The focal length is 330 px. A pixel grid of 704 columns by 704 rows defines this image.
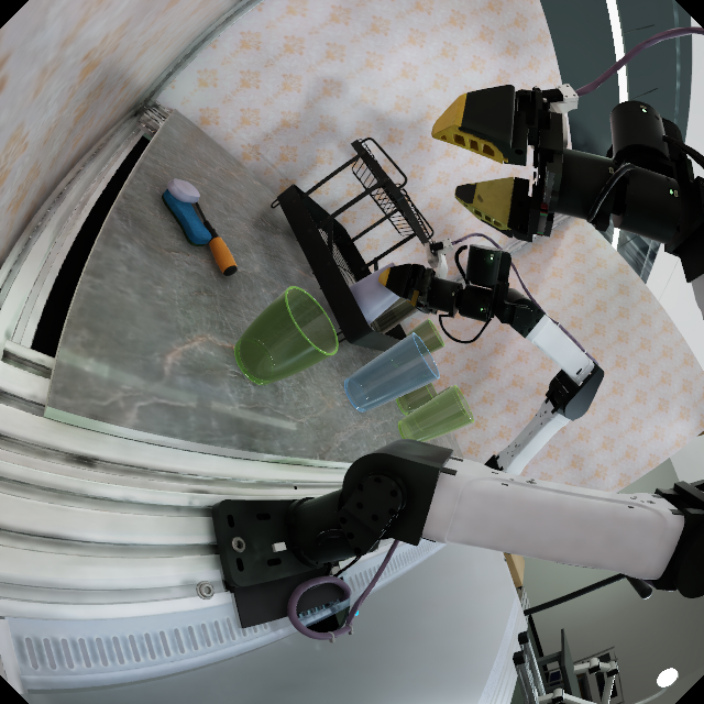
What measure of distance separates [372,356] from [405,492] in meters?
0.544

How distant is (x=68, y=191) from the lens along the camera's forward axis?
0.271 metres

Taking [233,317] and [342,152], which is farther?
[342,152]

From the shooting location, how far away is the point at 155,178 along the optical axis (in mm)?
356

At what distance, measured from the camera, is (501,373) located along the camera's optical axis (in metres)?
1.109

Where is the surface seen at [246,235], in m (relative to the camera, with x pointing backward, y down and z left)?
(-0.515, -0.197, 0.178)

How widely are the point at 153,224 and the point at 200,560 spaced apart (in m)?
0.349

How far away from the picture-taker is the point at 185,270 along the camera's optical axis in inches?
13.22

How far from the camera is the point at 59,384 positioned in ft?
0.519

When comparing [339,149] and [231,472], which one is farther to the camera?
[339,149]

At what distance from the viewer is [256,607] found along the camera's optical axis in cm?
18.9

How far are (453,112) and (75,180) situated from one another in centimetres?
45.5

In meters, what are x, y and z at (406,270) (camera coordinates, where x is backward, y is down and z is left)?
(-0.536, -0.138, -0.091)

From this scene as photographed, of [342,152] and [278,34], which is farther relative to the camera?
[342,152]

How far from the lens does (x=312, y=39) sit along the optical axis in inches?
18.62

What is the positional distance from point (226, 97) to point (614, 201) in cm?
74.2

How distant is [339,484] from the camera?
427mm
